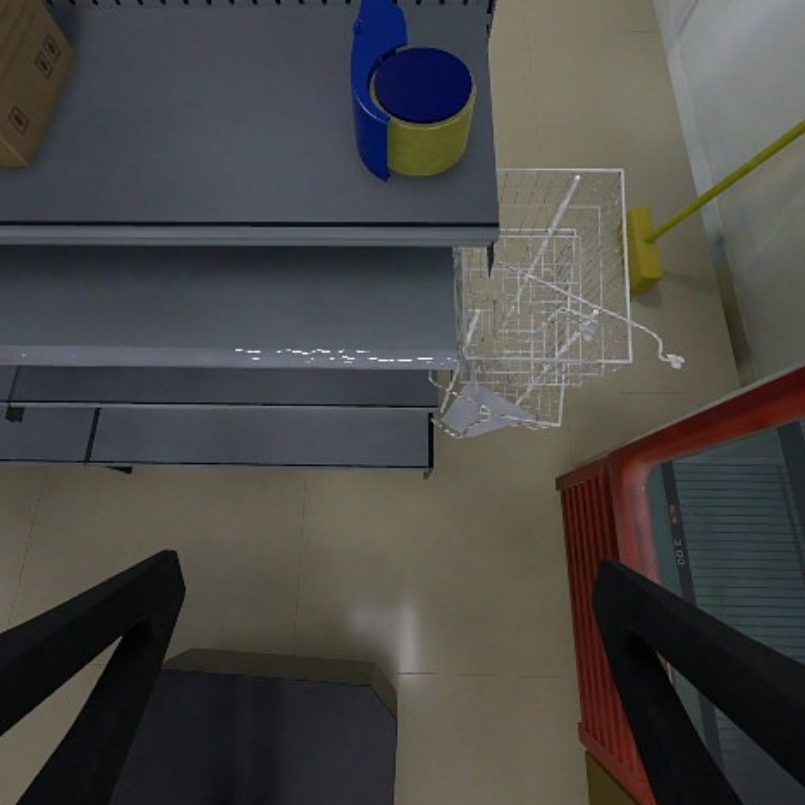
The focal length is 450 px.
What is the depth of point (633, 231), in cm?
145.3
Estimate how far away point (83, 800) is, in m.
0.076
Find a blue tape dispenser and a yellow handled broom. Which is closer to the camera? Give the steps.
Blue tape dispenser: at (425, 95), depth: about 35.6 cm
Yellow handled broom: at (639, 255), depth: about 142.3 cm
Comparison: 35.6 < 142.3
Closer to the camera: blue tape dispenser
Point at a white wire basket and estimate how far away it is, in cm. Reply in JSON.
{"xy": [583, 327], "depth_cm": 73.0}
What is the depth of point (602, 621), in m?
0.102
